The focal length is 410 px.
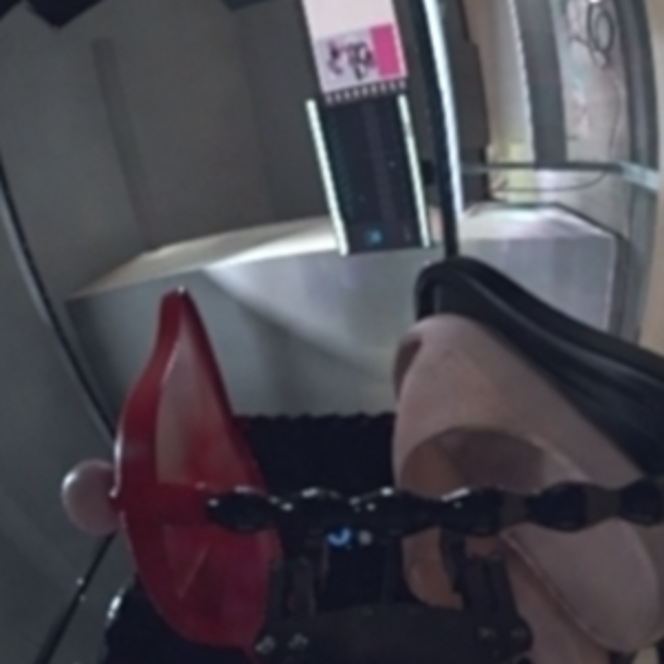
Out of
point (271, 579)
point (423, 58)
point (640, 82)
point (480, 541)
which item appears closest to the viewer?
point (271, 579)

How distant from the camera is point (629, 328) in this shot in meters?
1.35

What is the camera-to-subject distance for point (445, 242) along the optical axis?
3.121 ft

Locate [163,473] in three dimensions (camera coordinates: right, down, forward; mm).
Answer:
(-69, 56, 151)

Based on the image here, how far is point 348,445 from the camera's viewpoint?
1.61 m

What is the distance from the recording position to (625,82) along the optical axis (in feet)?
3.42

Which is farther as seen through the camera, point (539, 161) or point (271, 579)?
point (539, 161)

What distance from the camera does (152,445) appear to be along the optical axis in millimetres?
134

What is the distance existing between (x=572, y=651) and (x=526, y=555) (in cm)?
7.1

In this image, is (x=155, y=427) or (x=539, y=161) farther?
(x=539, y=161)

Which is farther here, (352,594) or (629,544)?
(352,594)

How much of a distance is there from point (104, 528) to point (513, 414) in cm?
18.1

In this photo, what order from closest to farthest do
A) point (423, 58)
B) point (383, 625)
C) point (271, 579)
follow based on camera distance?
point (383, 625)
point (271, 579)
point (423, 58)

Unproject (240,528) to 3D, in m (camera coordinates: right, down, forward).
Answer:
(-0.029, 0.060, 0.114)

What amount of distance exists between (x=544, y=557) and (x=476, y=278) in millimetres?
160

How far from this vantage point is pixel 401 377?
317 mm

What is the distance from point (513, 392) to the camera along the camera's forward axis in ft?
0.59

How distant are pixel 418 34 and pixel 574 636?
1015mm

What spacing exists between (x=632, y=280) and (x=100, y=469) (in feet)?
5.72

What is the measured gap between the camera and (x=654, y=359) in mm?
123

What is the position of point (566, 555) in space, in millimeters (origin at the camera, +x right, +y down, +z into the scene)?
(113, 103, 152)

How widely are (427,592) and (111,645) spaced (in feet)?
5.55

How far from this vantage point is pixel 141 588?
55.21 inches
